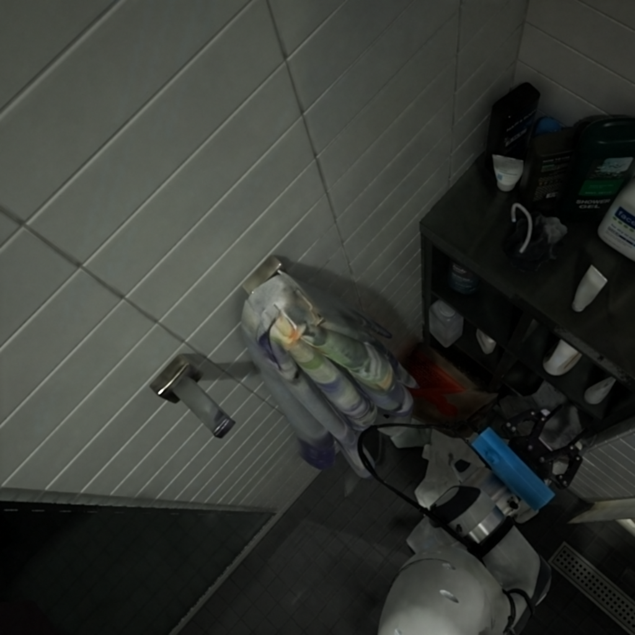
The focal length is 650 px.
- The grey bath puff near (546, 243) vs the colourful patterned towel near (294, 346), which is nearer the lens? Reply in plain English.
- The colourful patterned towel is nearer the lens.
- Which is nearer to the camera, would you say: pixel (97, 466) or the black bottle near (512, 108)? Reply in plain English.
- Pretty sure it's pixel (97, 466).
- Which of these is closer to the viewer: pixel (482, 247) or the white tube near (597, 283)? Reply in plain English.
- Closer: the white tube near (597, 283)
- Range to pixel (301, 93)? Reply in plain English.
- That's 56.4 cm.
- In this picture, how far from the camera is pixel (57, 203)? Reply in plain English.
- Its depth is about 43.2 cm.
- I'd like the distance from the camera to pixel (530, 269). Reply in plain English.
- That's 95.4 cm.
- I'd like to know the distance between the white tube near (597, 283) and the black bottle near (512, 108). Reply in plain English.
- About 26.8 cm apart.
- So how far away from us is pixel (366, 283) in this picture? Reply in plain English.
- About 105.3 cm from the camera.
